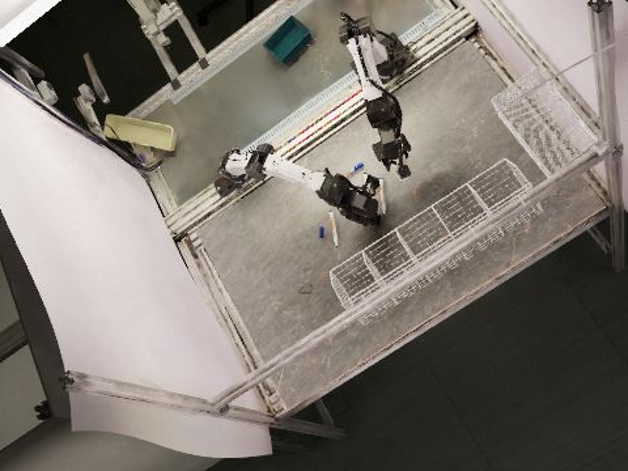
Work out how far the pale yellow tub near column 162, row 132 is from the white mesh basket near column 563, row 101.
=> Best guess: 1.48 m.
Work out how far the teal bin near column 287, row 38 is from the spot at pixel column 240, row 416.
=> Best guess: 1.35 m.
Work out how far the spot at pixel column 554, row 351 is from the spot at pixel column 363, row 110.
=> Best guess: 1.14 m.
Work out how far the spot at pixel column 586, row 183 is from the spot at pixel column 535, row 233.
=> Best guess: 0.20 m.
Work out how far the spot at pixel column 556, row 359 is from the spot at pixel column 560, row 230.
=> Best guess: 0.80 m.
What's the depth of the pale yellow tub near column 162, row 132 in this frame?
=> The depth is 2.84 m.
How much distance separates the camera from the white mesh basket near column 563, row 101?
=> 1.95 m or so.
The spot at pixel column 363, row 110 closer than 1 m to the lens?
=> Nope
